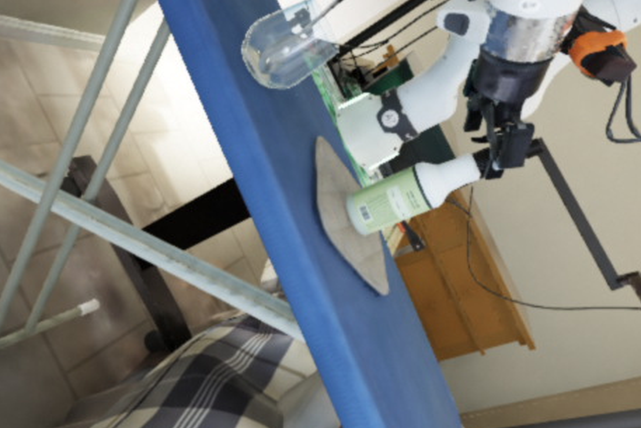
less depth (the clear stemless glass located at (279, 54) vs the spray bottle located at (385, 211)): the clear stemless glass
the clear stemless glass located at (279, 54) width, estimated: 3.2 in
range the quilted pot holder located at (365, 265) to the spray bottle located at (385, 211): 3.2 in
